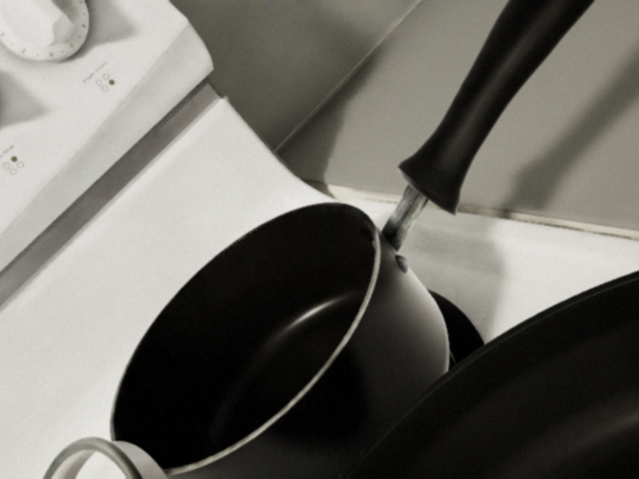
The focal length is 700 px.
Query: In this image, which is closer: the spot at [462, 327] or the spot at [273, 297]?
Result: the spot at [462, 327]
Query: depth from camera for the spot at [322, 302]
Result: 38.1 cm
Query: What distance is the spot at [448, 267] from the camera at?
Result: 36.9 cm
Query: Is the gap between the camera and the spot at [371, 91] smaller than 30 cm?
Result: no
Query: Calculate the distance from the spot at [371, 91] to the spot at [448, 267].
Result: 27.9 cm
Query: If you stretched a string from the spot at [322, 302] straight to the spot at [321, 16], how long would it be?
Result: 35.0 cm
